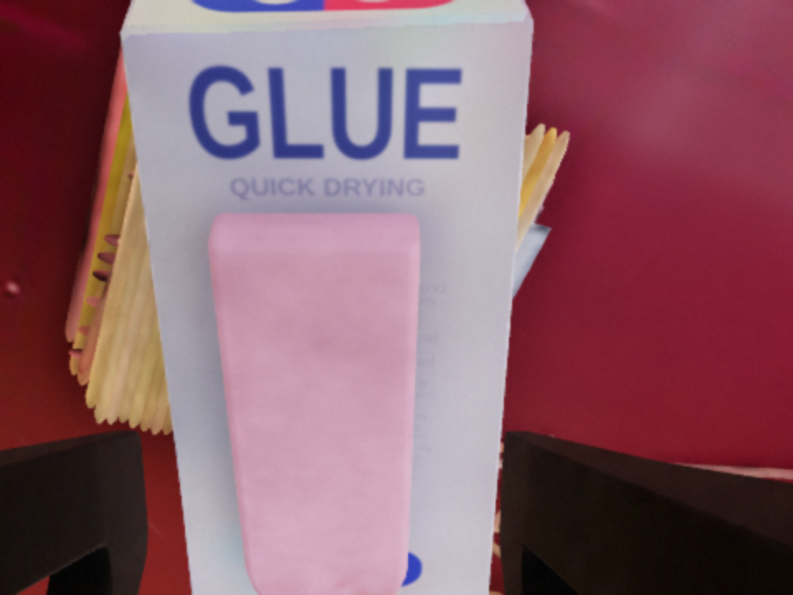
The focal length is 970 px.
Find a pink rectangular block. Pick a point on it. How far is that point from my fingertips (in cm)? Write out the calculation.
Where the fingertips would meet: at (323, 488), depth ≈ 10.7 cm
Pink rectangular block: at (309, 471), depth ≈ 12.8 cm
Ahead = object depth − fingertip depth = 12.8 − 10.7 = 2.1 cm
Right of the fingertips ≈ -0.3 cm
Down from the fingertips ≈ 0.2 cm
Total distance = √(ahead² + right² + down²) = √(2.1² + (-0.3)² + 0.2²) = 2.1 cm
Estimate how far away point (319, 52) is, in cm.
10.0
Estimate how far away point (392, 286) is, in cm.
11.0
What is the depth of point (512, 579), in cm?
9.8
